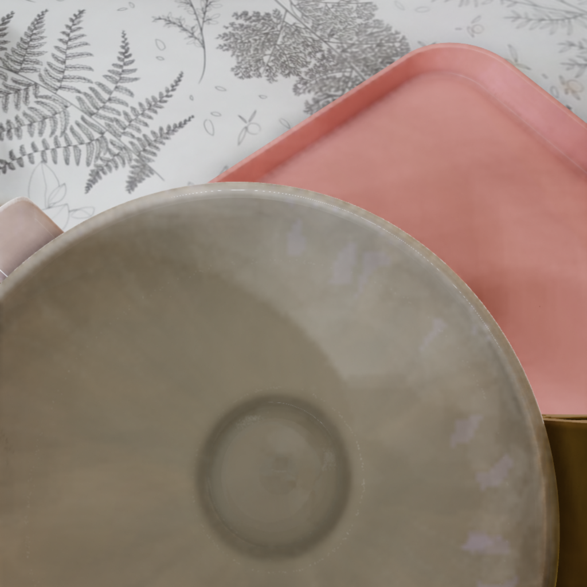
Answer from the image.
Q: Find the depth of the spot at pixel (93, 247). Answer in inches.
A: 2.9 in.
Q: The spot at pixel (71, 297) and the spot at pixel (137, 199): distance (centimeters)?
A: 2.0 cm.
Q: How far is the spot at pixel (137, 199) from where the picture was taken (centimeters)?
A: 7.3 cm.
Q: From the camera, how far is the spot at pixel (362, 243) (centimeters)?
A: 7.4 cm.
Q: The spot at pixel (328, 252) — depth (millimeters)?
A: 81 mm.
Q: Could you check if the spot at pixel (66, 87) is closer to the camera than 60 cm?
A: Yes.
